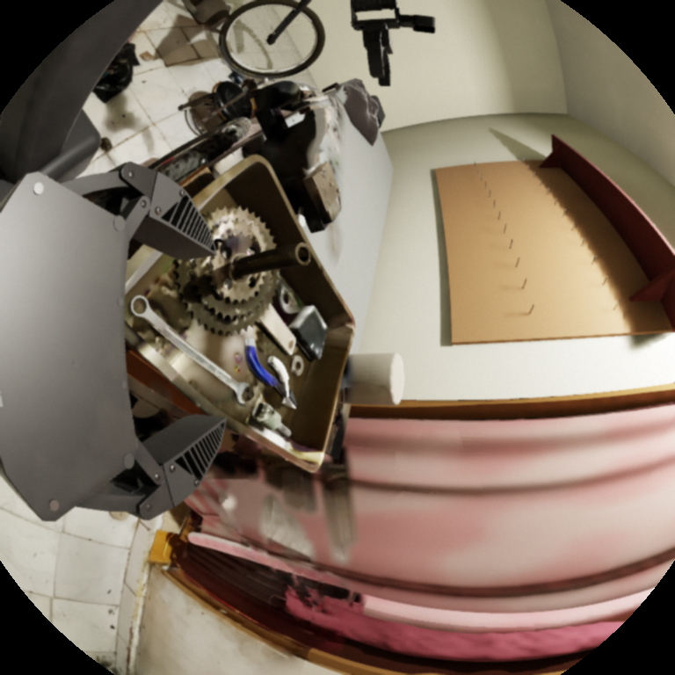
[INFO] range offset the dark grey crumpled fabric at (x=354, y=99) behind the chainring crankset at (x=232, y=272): 53 cm
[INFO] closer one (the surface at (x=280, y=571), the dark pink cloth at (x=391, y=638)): The dark pink cloth at (x=391, y=638)
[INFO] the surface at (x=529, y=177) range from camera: 107 cm
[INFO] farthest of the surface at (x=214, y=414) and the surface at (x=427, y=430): The surface at (x=427, y=430)
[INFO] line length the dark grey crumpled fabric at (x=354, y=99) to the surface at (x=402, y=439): 126 cm
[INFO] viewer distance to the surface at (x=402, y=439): 69 cm
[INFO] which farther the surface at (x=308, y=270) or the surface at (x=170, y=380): The surface at (x=308, y=270)
